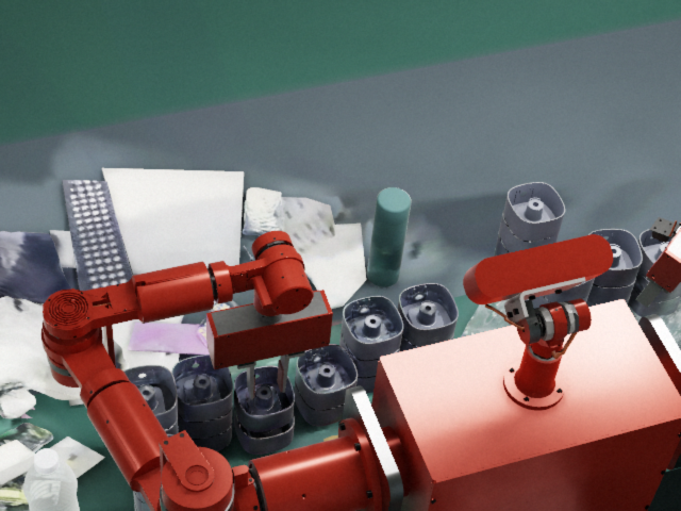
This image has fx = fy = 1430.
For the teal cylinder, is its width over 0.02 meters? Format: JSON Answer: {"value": true}
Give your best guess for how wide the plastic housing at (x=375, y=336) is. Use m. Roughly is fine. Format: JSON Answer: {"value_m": 0.1}
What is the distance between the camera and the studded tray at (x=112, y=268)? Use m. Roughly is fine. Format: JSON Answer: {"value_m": 2.3}
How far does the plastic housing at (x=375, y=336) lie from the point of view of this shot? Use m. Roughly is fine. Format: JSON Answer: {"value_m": 2.1}
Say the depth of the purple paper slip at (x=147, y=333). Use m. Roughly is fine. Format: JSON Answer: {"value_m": 2.2}
